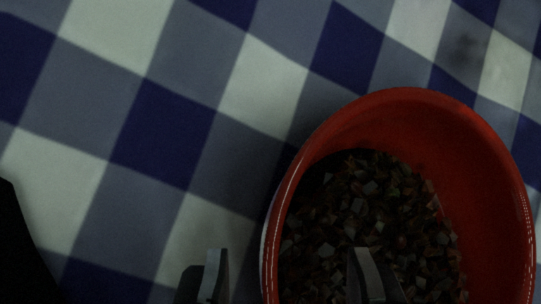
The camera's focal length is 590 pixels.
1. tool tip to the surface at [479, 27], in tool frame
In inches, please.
right: 5.1, up: 2.7 and forward: 8.1
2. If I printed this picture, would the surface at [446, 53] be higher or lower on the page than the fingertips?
Higher.
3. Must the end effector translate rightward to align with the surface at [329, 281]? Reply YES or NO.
YES.
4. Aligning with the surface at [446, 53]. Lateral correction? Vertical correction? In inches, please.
right: 4.1 and up: 2.1
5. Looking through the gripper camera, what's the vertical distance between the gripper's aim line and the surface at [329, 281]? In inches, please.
down: 1.9
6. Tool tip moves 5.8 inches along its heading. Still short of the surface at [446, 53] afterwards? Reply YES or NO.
YES.
